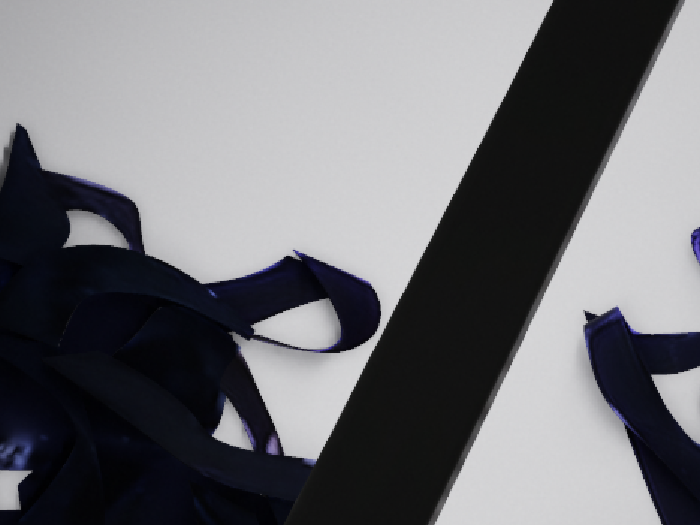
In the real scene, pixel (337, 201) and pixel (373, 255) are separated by 0.2 feet, point to point.
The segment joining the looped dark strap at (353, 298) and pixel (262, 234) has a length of 0.4 feet.
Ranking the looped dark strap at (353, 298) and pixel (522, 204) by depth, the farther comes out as the looped dark strap at (353, 298).
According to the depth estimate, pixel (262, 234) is 5.7 feet from the camera.
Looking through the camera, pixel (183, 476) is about 5.4 feet away.
